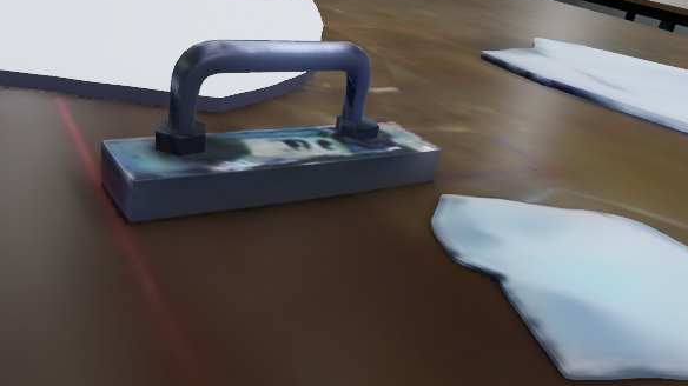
In the depth comparison of point (91, 147) and point (177, 88), the closer one is point (177, 88).
Measured from the camera, the metal weight near (138, 184) is 27.4cm away.
The small white cloth offcut near (663, 287) has a depth from the camera of 29.1cm.
Between point (575, 133) and point (264, 206), the greater distance from the camera belongs to point (575, 133).
Behind point (289, 252), at a greater camera distance, sits point (531, 198), by 11.0cm.
Along the camera's viewing axis, point (263, 82) is 48.6cm out.
In the real scene, the small white cloth offcut near (663, 287) and the metal weight near (138, 184) are separated by 24.7cm, point to point.
